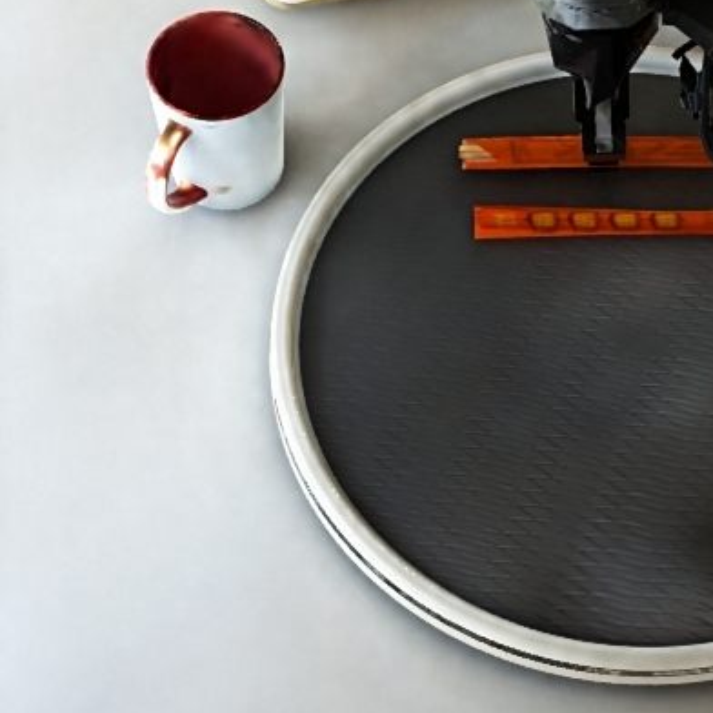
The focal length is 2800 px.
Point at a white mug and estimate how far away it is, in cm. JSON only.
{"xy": [199, 111], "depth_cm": 184.8}
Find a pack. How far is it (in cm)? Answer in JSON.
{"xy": [686, 150], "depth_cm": 182.2}
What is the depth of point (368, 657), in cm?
164.7
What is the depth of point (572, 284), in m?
1.78
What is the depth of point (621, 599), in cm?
165.1
